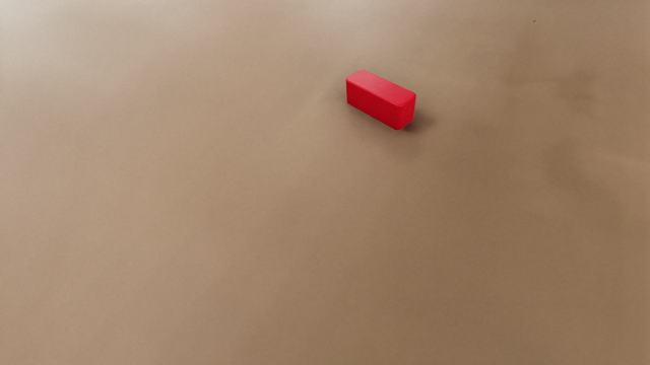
### Is the spot at pixel (472, 110) nearer the camera than the spot at pixel (581, 13), or is it the reverse? Reply in plain English.
It looks like the spot at pixel (472, 110) is nearer.

### distance from the spot at pixel (198, 265) to the spot at pixel (472, 110)? Reply in plain English.
~12.6 cm

### Say the depth of the spot at pixel (485, 110). Reply in plain English.
Somewhere near 14.4 cm.

### What distance separates the spot at pixel (62, 62) from the camera? Reply in plain English.
The camera is 21.7 cm from the spot at pixel (62, 62).

### Relative to the camera, is the spot at pixel (198, 265) farther off than the spot at pixel (0, 74)?
No

### In this picture, how far from the camera is the spot at pixel (335, 131)? Reply in plain English.
14.5 cm, roughly.

